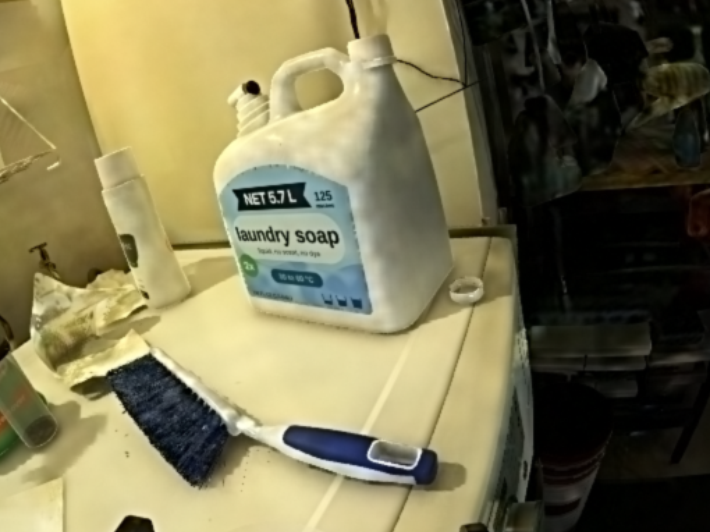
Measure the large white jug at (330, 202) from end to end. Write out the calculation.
Real size ≈ 26.7 cm
Endpoints: (294, 58), (362, 329)
Size in the image = √((362 − 294)² + (329 − 58)²) = 279 px
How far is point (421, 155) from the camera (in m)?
0.38
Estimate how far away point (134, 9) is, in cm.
73.0
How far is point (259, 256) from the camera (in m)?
0.41
